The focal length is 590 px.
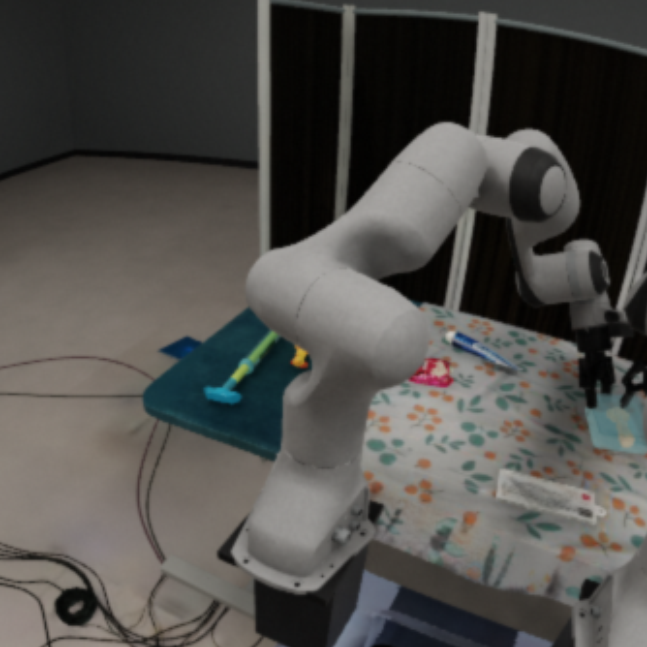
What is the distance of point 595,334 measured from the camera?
3.626ft

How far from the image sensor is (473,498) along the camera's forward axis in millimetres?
900

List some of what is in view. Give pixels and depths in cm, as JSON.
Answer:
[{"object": "white ruler set package", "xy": [525, 496], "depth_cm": 90.0}]

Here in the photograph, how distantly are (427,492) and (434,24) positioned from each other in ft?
4.301

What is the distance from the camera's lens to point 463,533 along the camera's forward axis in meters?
0.872

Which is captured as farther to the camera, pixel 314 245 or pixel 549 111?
pixel 549 111

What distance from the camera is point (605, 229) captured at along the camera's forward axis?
1.573 metres

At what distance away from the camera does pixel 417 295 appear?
191.6 cm

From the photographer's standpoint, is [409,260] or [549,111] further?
[549,111]

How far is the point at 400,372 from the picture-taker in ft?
1.993

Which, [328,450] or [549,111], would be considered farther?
[549,111]

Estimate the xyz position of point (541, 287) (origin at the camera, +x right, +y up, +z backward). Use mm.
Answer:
(417, 78, -1081)

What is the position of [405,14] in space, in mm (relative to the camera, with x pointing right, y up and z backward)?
(258, 922, -1588)

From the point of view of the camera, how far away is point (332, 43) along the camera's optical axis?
1699mm

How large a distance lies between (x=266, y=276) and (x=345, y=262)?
95mm

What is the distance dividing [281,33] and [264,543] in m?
1.243

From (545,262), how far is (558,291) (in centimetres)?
6.1

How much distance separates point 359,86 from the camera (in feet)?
5.956
